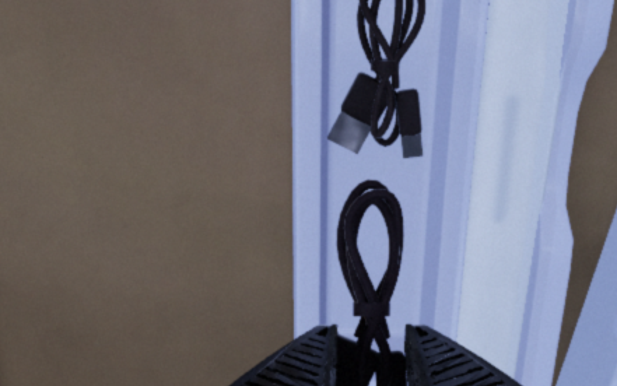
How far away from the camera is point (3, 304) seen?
0.844ft

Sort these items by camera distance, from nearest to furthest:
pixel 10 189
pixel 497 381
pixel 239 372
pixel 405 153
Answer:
1. pixel 497 381
2. pixel 405 153
3. pixel 10 189
4. pixel 239 372

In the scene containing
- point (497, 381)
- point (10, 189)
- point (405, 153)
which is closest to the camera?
point (497, 381)

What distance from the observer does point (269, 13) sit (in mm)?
213

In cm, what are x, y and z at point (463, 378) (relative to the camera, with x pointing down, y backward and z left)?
(4.0, -13.0, -3.3)

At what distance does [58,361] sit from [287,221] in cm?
11.7

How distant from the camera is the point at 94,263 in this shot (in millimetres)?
249

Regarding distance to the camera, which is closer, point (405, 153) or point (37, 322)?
point (405, 153)

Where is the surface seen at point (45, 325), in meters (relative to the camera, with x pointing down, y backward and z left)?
(0.054, -0.259, 0.107)

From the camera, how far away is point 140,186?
0.237m

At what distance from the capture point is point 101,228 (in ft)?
0.799

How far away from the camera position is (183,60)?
22.1 centimetres

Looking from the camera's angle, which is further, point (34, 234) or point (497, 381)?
point (34, 234)

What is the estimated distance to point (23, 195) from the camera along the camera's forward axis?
0.791 feet

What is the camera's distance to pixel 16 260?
250mm

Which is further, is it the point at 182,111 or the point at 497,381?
the point at 182,111

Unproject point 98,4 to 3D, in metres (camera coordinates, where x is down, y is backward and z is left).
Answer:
(-0.064, -0.216, 0.071)

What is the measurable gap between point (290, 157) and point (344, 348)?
9.1 centimetres

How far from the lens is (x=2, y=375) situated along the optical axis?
0.269 metres

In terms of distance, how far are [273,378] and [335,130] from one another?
105mm

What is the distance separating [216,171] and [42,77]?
68 millimetres

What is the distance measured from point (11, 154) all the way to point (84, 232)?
0.126ft

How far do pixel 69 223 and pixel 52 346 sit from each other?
57 mm
